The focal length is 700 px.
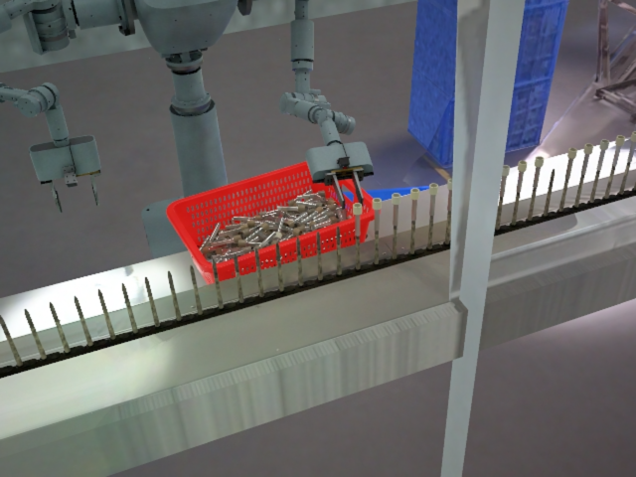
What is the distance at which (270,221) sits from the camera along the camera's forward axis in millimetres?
2056

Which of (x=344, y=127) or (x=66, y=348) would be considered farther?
(x=344, y=127)

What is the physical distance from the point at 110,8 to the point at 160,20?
0.454 ft

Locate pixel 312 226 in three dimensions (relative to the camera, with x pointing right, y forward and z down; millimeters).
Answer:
(-15, 1988, -35)

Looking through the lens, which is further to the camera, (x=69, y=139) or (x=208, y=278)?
(x=208, y=278)

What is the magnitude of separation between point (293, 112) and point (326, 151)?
37.3 centimetres

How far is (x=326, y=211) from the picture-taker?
6.798ft

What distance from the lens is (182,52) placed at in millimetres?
2221

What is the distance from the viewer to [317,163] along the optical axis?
1748mm

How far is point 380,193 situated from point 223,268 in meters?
1.431

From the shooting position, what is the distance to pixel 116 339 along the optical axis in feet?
5.272

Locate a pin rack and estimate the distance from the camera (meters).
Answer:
[576,204], 1.942 meters

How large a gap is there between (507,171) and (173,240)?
1.391 m

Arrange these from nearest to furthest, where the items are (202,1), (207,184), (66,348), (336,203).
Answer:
1. (66,348)
2. (202,1)
3. (336,203)
4. (207,184)

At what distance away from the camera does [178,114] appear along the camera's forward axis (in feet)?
8.020

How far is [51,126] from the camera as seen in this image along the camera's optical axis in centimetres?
170.4

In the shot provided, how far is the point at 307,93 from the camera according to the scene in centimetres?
220.8

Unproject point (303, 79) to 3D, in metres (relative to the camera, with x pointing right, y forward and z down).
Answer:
(-0.045, 2.202, -0.500)
